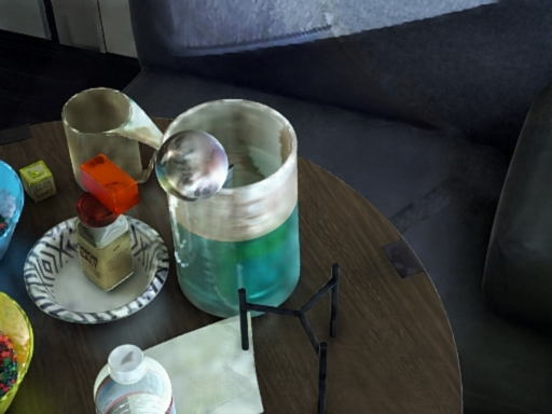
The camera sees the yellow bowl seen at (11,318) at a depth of 1098 millimeters.
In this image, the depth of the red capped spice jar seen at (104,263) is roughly 1146 millimeters.
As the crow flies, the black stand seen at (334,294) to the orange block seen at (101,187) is 253 millimeters.
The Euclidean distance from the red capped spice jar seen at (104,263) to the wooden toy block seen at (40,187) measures 171 millimeters.
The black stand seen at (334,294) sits 1084 millimeters from the camera.
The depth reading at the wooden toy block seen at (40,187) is 1266 millimeters.
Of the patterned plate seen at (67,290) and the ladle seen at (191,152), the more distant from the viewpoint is the patterned plate.
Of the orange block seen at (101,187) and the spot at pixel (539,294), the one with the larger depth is the spot at pixel (539,294).
